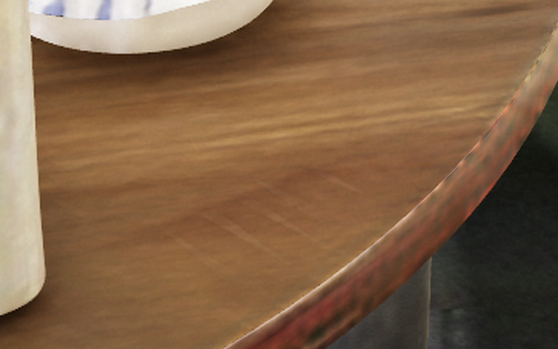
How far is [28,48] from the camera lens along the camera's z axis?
2.543 ft

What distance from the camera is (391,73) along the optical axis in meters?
0.910

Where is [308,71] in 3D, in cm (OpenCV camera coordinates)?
(0.9, -3.2, 91.1)

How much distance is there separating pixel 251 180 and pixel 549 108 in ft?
6.167

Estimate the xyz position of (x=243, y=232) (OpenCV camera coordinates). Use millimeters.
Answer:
(-10, 17, 847)

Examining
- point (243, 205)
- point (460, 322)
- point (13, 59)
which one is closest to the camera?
point (13, 59)

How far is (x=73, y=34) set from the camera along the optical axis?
0.904m

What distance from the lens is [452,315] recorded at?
2.488 meters

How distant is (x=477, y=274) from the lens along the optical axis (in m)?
2.533

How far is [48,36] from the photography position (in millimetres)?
913

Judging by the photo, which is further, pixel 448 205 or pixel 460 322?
pixel 460 322

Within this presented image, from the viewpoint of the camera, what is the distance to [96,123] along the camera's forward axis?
0.889 metres

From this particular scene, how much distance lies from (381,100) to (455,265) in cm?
165.2

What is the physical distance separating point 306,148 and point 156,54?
0.222ft

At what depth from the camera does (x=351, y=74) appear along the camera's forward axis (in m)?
0.910

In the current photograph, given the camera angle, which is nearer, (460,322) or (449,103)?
(449,103)

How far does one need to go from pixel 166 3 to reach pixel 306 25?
0.068m

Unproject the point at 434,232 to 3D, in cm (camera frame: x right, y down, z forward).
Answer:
(4.6, 1.7, 87.3)

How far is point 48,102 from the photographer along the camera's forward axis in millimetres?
898

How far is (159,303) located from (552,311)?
5.559ft

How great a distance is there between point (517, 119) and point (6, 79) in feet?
0.657

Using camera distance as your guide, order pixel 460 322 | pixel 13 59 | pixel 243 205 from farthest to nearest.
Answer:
pixel 460 322
pixel 243 205
pixel 13 59
